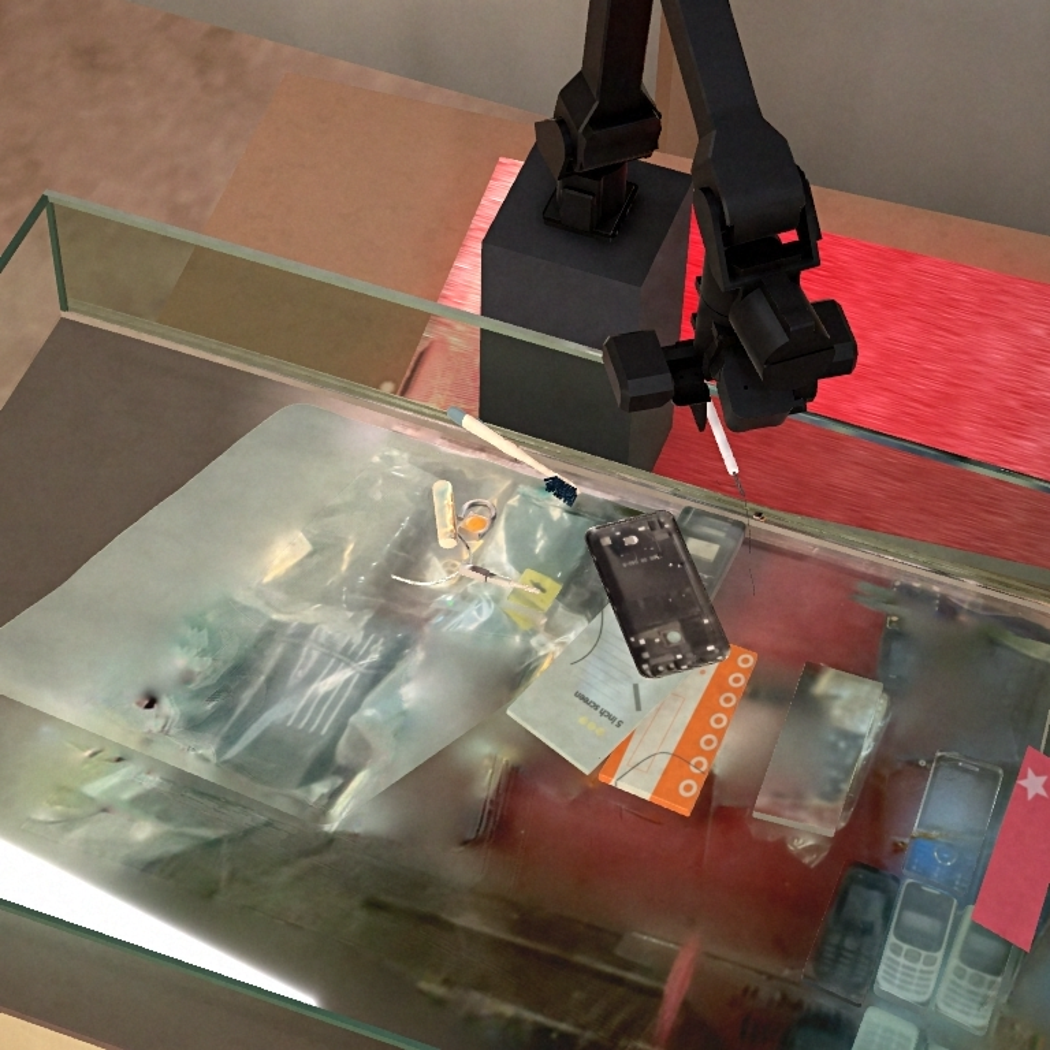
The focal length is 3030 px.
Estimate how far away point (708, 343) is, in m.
2.252
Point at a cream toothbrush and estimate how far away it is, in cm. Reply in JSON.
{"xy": [562, 483], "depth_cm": 232.8}
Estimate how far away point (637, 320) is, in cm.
251.1
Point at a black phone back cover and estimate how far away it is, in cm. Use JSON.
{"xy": [663, 615], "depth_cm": 226.3}
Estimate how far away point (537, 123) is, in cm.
246.7
